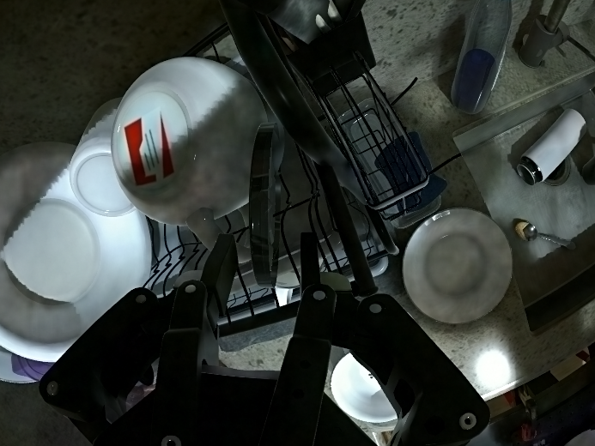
Question: Relative to the camera, is the white bottle seen at (549,158) nearer than the black dish rack seen at (317,71)? Write 1 for yes and 0 for no.
Answer: 0

Question: Relative to the camera, is the spoon seen at (525,232) nearer than the white bowl seen at (478,275)? Write 1 for yes and 0 for no.
Answer: 0

Question: Relative to the camera, is the dark disc seen at (264,205) nearer than point (66,310)? Write 1 for yes and 0 for no.
Answer: 1

Question: Relative to the camera, is point (545,92) nearer than point (33,125)? Write 1 for yes and 0 for no.
Answer: 0

Question: Relative to the camera, is point (469,236) nearer than point (359,245)? Write 1 for yes and 0 for no.
Answer: 0

Question: Relative to the camera, is point (372,348) nearer than point (500,334)? Write 1 for yes and 0 for no.
Answer: 1

Question: how far is the white bottle seen at (549,158) from the white bowl seen at (478,275) in real life
(Unit: inches) Round it.
Answer: 12

